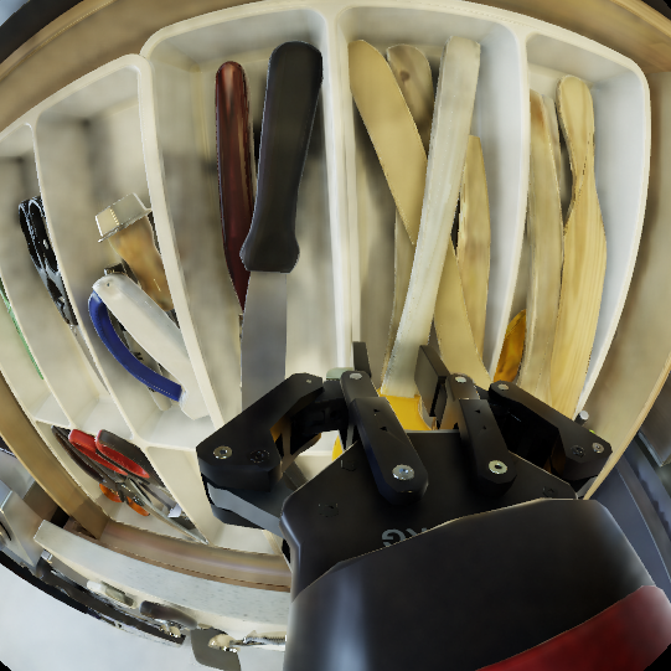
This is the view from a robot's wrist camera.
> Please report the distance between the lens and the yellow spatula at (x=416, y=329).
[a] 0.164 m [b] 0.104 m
a
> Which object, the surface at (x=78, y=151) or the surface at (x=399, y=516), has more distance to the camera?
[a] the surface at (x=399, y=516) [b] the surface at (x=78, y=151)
b
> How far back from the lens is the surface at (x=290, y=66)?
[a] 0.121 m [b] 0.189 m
a
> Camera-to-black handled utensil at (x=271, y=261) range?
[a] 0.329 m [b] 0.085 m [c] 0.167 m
c
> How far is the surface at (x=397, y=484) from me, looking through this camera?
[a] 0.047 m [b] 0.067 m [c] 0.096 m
b
